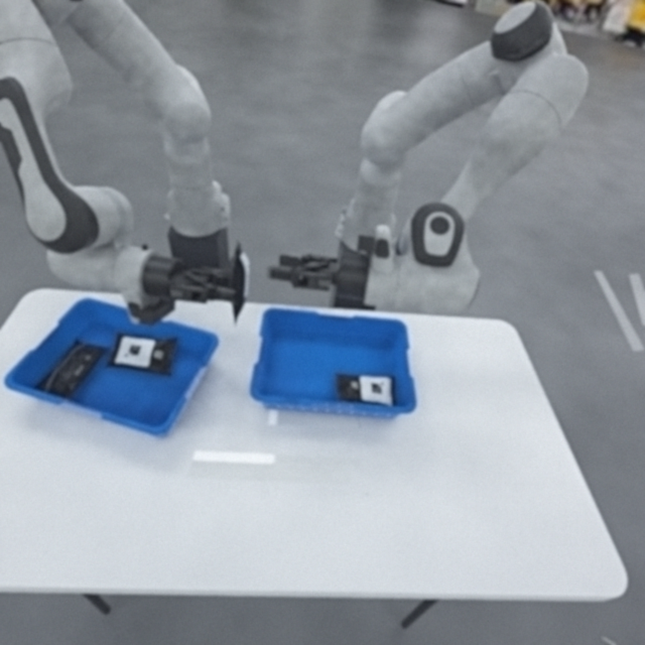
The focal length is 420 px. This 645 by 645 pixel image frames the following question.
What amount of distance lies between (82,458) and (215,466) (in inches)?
9.30

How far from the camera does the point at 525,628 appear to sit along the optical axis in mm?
1349

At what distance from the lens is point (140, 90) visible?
35.36 inches

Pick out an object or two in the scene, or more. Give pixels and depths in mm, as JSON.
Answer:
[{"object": "package", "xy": [239, 286], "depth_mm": 702}, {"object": "blue bin", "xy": [287, 356], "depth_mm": 950}]

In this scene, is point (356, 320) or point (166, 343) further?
point (356, 320)

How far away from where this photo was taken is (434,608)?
1360 mm

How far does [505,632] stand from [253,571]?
1.119 metres

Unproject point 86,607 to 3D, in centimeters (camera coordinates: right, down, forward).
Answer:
(-70.6, 85.0, 126.5)

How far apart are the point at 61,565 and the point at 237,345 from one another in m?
0.493

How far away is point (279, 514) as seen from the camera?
0.731 m

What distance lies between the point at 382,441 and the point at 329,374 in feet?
0.604

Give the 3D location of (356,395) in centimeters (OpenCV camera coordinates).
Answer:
(6.9, 14.8, 86.1)

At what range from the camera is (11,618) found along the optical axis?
1229 millimetres

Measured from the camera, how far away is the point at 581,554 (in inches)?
29.06

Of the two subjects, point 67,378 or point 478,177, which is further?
point 67,378

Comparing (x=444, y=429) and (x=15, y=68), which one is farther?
(x=444, y=429)

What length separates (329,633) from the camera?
1285 millimetres

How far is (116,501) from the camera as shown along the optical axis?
718 millimetres
